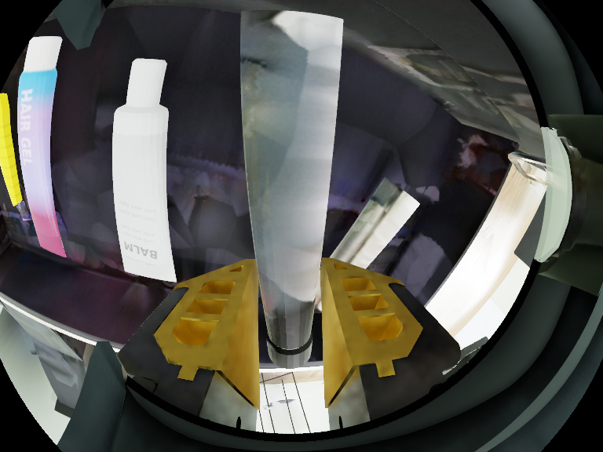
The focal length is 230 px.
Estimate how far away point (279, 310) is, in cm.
9.3
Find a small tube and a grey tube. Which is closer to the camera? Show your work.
Small tube: pixel (381, 209), depth ≈ 12.8 cm
Grey tube: pixel (305, 115), depth ≈ 6.5 cm
Compare the depths: 6.5 < 12.8
Closer: grey tube
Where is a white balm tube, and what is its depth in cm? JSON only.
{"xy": [148, 171], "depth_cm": 8.9}
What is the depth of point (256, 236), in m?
0.08
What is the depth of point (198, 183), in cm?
11.6
